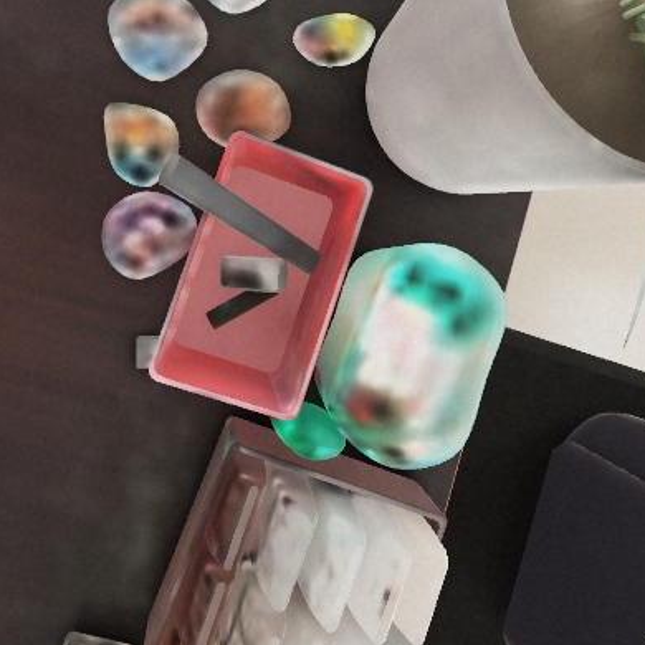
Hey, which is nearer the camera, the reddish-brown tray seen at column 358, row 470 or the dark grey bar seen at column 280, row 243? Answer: the dark grey bar
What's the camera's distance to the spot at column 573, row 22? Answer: 16.4 centimeters
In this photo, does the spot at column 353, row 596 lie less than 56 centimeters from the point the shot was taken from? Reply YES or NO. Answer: YES
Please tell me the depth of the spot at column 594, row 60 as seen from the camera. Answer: 17.0 centimeters
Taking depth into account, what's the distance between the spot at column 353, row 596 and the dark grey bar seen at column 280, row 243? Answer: 20.2 centimeters
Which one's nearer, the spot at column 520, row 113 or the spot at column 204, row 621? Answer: the spot at column 520, row 113
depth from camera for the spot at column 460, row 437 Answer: 28.4 centimeters
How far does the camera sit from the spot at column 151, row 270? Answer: 25.7 centimeters
